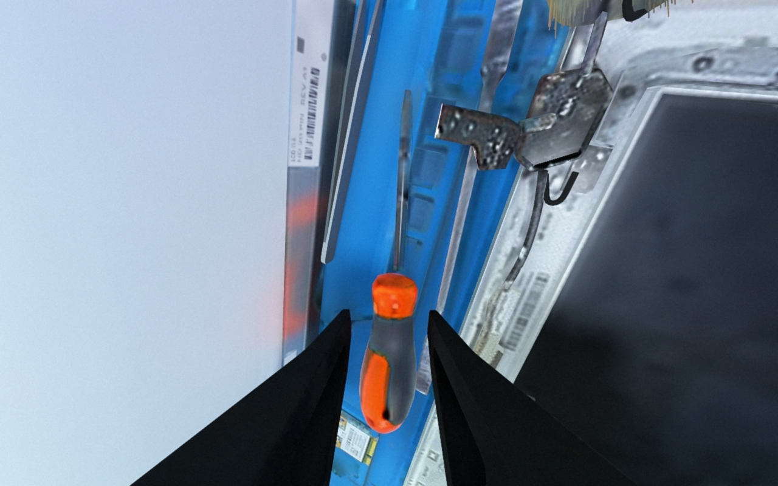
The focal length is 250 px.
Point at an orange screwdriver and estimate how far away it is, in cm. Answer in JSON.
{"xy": [387, 336], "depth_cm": 10.2}
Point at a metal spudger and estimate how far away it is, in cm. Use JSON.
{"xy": [502, 16], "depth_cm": 7.3}
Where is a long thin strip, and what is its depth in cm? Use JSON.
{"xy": [347, 139], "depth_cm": 9.9}
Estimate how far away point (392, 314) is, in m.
0.099
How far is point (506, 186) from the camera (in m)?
0.087
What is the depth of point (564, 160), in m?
0.073
